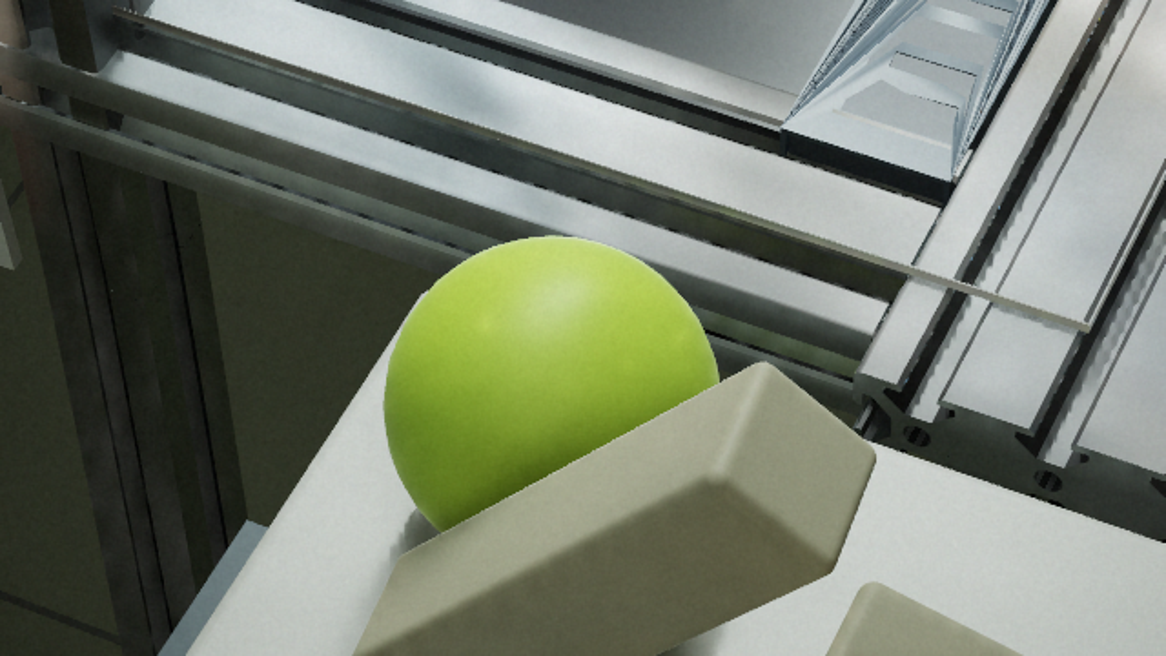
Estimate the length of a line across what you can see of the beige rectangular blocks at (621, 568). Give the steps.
True span ≈ 4.1 cm
Opposite edges: (566, 466), (666, 650)
Apparent span = √((666 − 566)² + (650 − 466)²) = 209 px
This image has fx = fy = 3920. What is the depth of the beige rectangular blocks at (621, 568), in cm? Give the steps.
Distance = focal length × true span / apparent span = 3920 × 4.1 / 209 = 76.9 cm
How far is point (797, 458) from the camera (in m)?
0.689
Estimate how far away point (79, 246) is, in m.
0.964
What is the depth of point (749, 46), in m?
0.897
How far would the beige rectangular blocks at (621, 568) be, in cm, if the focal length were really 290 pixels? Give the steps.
Distance = focal length × true span / apparent span = 290 × 4.1 / 209 = 5.7 cm
